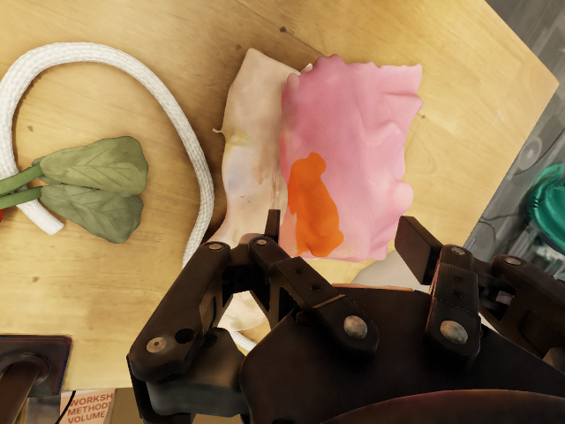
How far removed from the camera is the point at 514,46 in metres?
0.363

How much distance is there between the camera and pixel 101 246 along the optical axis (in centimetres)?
27.3

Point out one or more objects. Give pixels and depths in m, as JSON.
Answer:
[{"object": "radish plush", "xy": [100, 199], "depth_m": 0.250}, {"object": "white rope", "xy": [100, 52], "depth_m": 0.208}]

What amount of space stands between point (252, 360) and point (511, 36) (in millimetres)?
500

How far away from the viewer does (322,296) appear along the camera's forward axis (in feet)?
0.270

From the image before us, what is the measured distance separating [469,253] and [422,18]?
1.020ft

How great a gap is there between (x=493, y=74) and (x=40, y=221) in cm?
55.2

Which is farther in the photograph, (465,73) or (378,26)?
(465,73)

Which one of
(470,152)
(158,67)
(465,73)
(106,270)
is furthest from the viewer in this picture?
(470,152)

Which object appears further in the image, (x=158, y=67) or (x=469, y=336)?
(x=158, y=67)

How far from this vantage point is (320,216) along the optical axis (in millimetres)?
219

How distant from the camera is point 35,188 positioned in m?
0.229

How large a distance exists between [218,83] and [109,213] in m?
0.161

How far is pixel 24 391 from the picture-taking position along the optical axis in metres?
0.258

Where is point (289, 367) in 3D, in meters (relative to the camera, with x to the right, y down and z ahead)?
(0.002, 0.038, 0.066)

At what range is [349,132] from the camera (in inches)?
9.75

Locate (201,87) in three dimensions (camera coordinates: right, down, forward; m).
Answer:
(-0.075, -0.117, 0.252)

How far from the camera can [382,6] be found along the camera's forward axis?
0.930 ft
